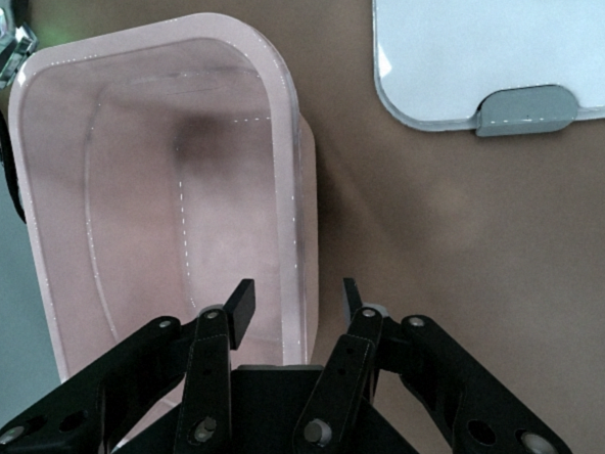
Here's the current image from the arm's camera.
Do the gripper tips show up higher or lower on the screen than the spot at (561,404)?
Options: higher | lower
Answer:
higher
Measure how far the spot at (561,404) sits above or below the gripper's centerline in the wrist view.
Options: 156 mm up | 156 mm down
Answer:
156 mm down
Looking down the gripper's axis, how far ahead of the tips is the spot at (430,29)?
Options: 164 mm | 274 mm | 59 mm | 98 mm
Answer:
98 mm
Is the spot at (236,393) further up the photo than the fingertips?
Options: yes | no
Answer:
no
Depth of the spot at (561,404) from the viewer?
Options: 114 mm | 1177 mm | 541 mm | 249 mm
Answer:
249 mm
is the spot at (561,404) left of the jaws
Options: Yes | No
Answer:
No
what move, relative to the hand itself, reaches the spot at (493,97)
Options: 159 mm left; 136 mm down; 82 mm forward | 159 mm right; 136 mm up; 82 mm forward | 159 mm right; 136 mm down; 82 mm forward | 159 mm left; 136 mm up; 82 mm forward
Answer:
159 mm right; 136 mm up; 82 mm forward
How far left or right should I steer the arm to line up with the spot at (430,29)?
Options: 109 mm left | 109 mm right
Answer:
109 mm right
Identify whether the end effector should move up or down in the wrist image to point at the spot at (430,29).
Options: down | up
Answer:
up
